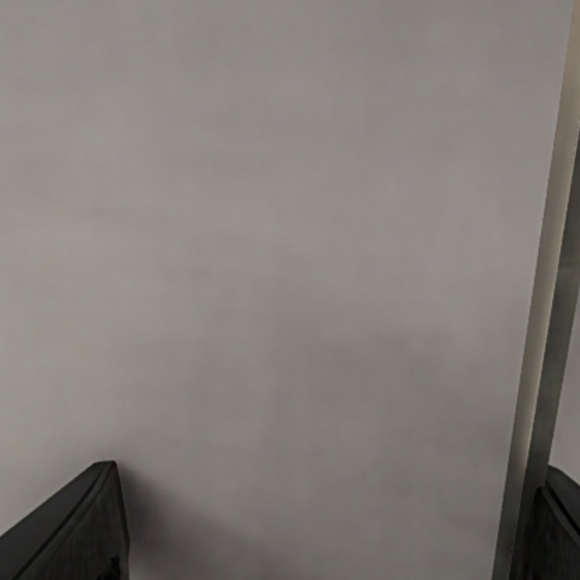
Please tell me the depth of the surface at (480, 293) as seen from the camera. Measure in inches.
2.7 in
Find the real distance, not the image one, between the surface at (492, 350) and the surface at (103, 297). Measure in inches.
1.7 in
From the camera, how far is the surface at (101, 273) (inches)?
3.2 in
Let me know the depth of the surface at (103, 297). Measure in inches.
3.3 in
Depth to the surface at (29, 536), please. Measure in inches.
3.0 in
